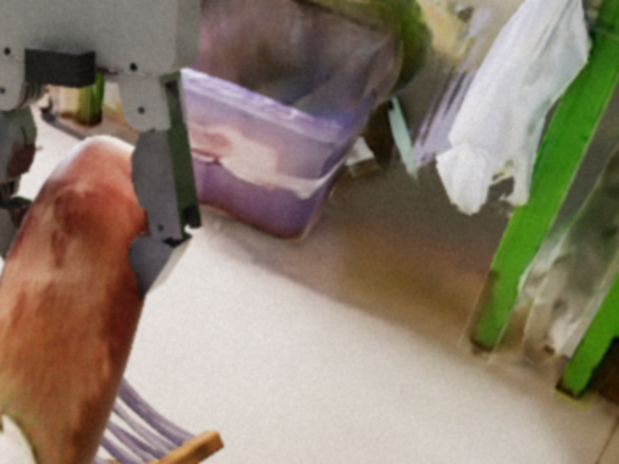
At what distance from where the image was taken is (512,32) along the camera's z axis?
1303 millimetres

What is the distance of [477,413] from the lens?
1.600 metres

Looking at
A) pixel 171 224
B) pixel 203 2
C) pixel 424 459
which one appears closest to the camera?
pixel 171 224

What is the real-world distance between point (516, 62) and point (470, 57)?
1144 mm

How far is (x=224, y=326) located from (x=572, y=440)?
0.562 metres

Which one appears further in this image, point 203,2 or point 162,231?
point 203,2

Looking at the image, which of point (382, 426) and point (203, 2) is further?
point (203, 2)

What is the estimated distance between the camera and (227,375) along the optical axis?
1.559 m

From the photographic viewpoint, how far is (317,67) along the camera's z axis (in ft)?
6.388

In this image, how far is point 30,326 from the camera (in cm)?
67.9

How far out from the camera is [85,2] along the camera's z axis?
66.7 centimetres

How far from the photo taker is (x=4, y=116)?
27.99 inches

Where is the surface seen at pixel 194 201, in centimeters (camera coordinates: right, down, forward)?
(-8.0, -2.1, 71.6)

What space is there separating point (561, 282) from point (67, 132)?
3.109 ft

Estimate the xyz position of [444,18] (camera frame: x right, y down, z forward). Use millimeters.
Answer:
(324, -518, 2553)

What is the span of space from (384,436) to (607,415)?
37.7cm

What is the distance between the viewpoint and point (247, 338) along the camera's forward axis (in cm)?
162.5

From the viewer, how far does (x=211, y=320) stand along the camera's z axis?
163.8cm

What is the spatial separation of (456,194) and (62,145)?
836 mm

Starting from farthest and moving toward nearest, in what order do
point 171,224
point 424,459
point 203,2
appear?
point 203,2, point 424,459, point 171,224

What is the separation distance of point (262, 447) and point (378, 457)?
170 millimetres

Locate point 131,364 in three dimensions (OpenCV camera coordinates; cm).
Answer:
(-27.0, 20.1, 153.6)
